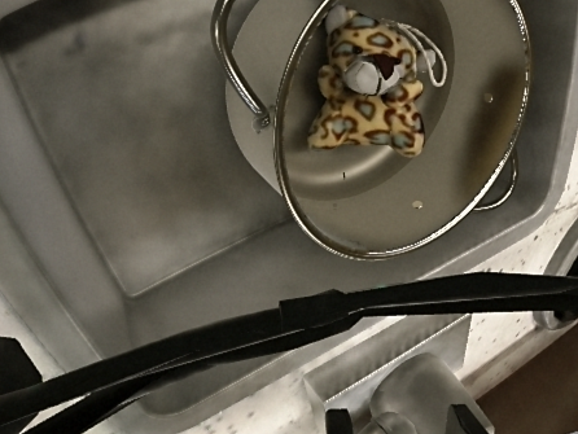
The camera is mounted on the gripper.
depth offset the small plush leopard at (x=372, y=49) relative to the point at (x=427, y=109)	-63 millimetres
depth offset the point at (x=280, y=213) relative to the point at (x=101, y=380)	188 millimetres
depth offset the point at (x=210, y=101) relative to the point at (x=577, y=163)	-39 millimetres
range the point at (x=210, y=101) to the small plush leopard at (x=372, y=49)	69 millimetres
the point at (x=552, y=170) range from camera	225 millimetres
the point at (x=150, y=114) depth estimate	187 millimetres
